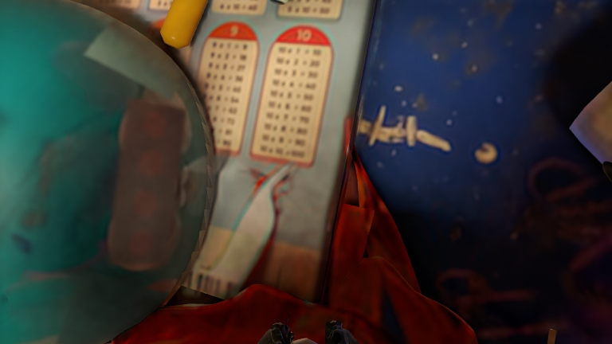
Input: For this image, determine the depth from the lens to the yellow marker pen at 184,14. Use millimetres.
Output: 199 mm
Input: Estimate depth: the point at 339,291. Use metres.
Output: 0.18 m
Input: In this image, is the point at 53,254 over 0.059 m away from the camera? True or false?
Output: true
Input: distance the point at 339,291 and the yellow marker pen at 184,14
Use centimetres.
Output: 13 cm
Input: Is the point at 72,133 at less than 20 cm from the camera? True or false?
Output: true
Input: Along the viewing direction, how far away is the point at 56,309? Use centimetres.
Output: 15 cm
